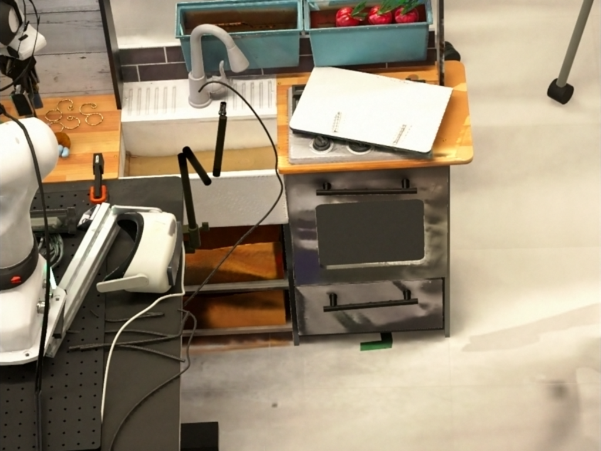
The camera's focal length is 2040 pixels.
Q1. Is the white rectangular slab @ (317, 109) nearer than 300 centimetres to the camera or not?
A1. Nope

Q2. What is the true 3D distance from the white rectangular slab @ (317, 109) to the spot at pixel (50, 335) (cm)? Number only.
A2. 87

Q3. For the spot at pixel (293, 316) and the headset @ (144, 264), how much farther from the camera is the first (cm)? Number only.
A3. 83

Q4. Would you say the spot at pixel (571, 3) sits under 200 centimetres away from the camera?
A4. Nope

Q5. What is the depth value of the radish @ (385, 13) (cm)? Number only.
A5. 416

